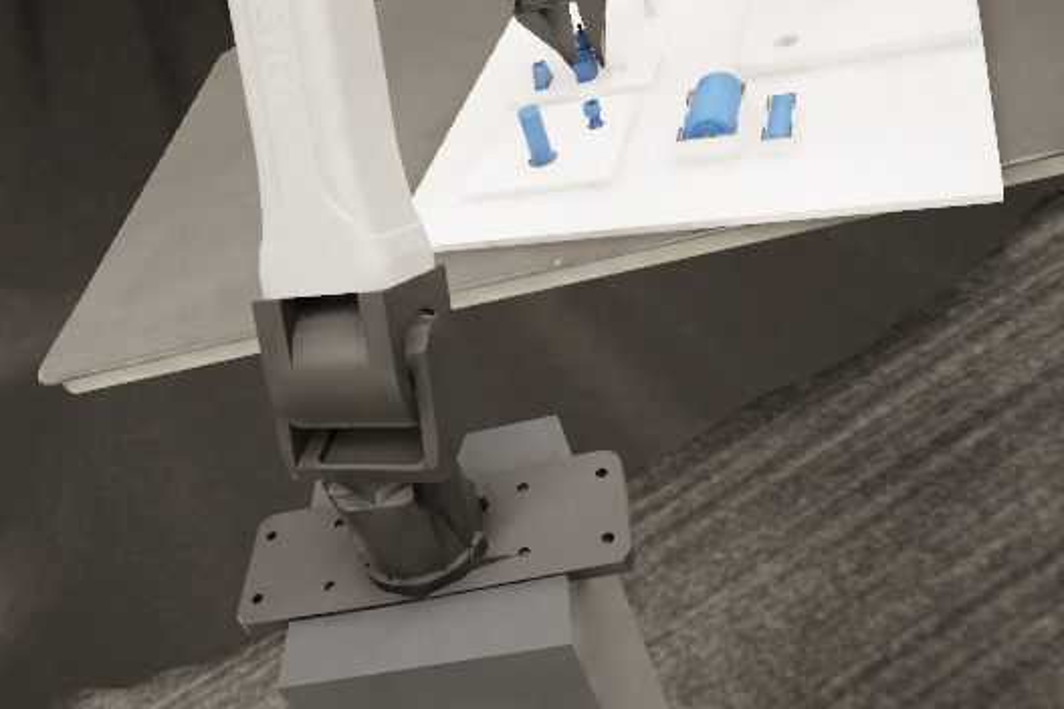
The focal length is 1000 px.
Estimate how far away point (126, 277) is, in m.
0.84
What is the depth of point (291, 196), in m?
0.42
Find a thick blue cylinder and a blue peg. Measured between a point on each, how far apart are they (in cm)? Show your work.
Thick blue cylinder: pixel (717, 95), depth ~ 65.7 cm
Blue peg: pixel (538, 144), depth ~ 70.3 cm
Difference in the image plane ~ 11.5 cm
Depth difference = 70.3 - 65.7 = 4.6 cm
Straight-line distance = sqrt(difference in the image plane**2 + depth difference**2) = sqrt(11.5**2 + 4.6**2) = 12.4 cm
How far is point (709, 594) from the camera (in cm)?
127.1
